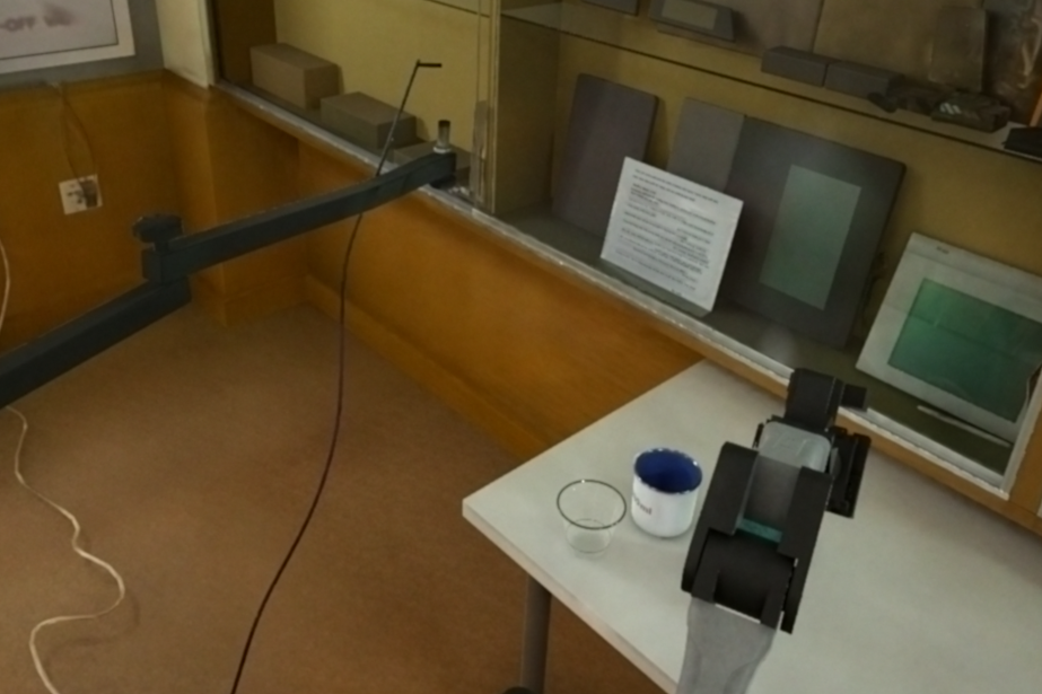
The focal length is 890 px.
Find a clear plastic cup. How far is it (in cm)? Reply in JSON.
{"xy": [598, 523], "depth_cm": 127.7}
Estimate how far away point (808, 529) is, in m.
0.692
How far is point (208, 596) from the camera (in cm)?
210.6
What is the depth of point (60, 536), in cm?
225.3
